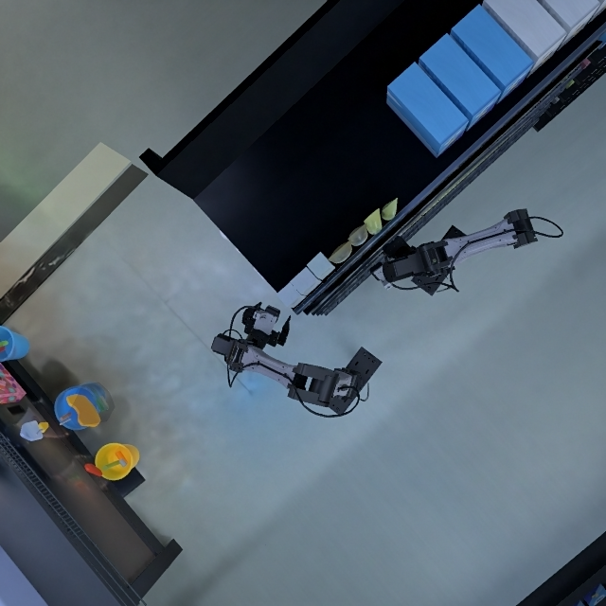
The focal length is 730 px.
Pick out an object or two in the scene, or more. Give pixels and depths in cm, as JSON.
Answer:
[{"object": "white box", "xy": [323, 267], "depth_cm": 183.4}]

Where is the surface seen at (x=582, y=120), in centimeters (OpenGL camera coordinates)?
(125.3, 81.6, -328.2)

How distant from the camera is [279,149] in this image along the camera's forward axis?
2.005 meters

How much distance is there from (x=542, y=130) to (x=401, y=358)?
120.6 cm

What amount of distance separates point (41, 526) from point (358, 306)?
1.608m

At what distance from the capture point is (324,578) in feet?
11.015

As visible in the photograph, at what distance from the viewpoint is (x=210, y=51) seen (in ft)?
11.352

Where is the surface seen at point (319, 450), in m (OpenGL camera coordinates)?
(0.076, -0.677, -3.371)

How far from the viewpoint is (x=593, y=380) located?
3255 mm

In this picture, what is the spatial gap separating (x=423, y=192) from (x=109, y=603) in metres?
1.855

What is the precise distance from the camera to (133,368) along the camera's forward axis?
346.8 cm

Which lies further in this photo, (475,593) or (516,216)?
(475,593)

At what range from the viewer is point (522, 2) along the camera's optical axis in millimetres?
1799

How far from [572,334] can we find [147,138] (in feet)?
7.085

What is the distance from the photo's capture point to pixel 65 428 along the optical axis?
331.4 cm

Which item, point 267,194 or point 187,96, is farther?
point 187,96

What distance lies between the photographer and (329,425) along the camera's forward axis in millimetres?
3369

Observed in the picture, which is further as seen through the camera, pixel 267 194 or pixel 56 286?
pixel 56 286
